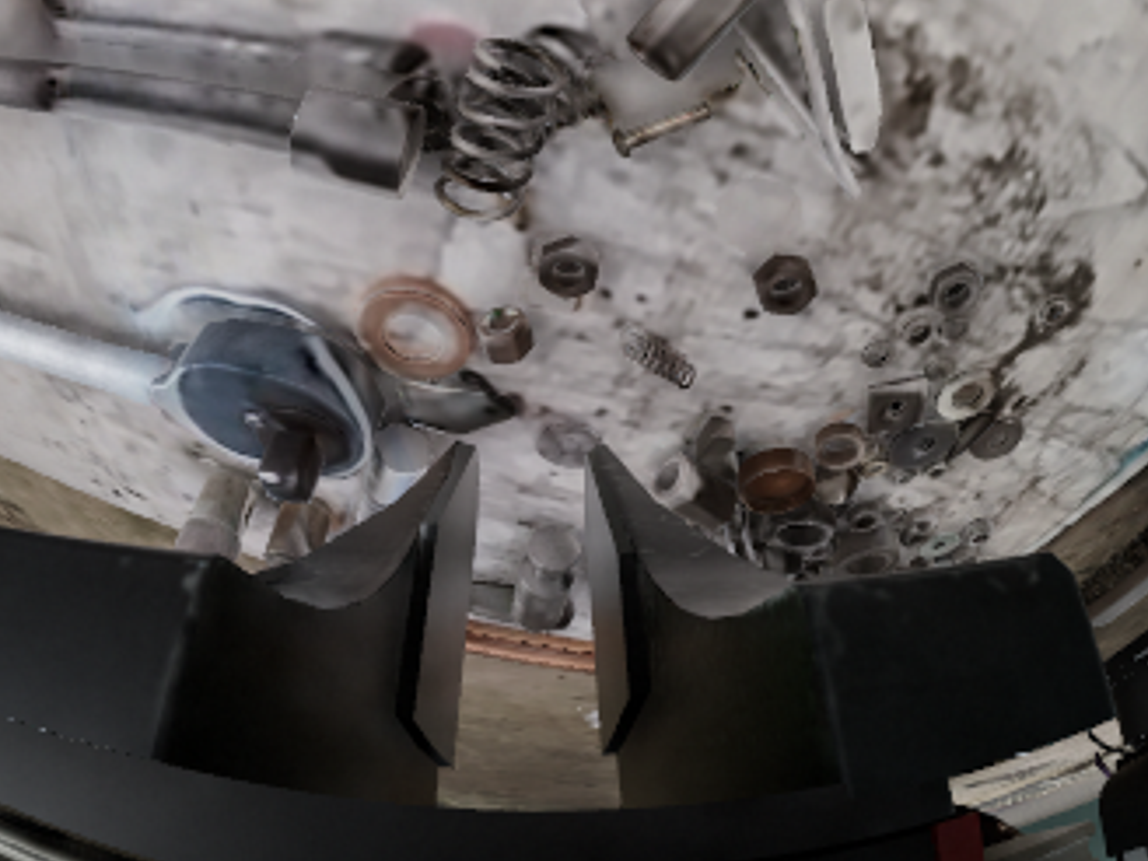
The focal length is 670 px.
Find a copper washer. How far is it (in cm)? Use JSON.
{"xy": [414, 372], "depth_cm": 18.3}
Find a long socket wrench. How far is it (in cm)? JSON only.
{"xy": [348, 141], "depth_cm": 11.6}
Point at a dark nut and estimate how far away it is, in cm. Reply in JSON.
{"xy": [582, 281], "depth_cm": 15.3}
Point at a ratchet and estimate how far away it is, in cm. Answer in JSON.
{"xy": [250, 390], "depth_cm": 16.8}
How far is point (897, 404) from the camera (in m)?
0.18
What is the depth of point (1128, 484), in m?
0.20
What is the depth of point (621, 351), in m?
0.17
